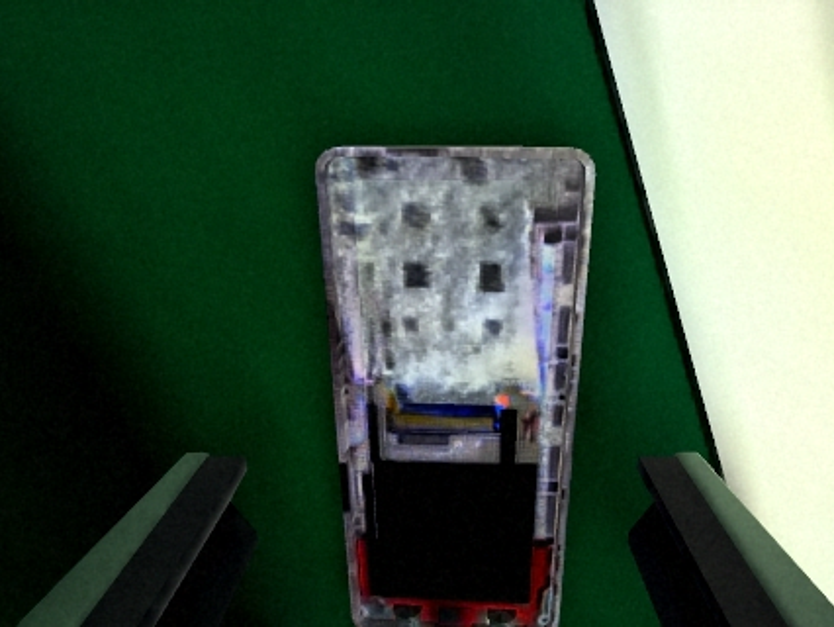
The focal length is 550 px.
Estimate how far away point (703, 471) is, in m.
0.10
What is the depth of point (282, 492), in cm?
15.3
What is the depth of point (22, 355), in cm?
14.4
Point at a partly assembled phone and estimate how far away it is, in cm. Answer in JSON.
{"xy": [451, 236], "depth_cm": 11.9}
